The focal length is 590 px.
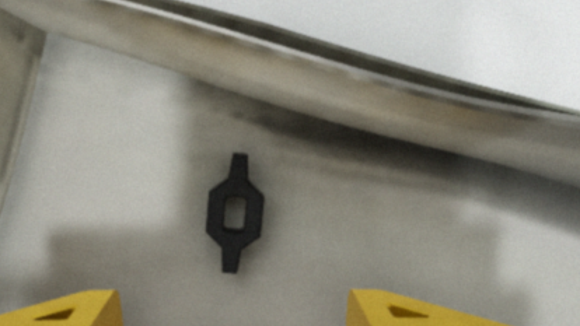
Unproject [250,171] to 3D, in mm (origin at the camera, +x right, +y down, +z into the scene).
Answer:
(-8, 2, 118)

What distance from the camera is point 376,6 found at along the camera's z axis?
11.9 centimetres

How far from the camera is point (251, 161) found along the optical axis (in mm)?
118

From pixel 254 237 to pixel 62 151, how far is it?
0.04 metres

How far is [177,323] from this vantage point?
12.2 centimetres

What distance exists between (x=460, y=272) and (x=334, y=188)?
32 mm

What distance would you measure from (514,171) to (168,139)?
0.230ft

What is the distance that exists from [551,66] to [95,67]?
3.60 inches

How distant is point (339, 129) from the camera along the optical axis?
0.390 ft

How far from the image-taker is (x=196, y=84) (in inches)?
4.53

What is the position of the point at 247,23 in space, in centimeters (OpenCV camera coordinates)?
(-0.6, -1.8, 7.7)

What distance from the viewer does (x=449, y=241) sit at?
124 mm

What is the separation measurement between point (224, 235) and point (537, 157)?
0.06 metres

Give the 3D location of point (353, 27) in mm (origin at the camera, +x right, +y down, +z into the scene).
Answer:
(13, -27, 119)

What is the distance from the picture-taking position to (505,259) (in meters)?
0.13

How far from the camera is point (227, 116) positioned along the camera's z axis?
0.382 ft

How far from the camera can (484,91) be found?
81mm

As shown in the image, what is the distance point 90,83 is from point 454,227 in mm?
79
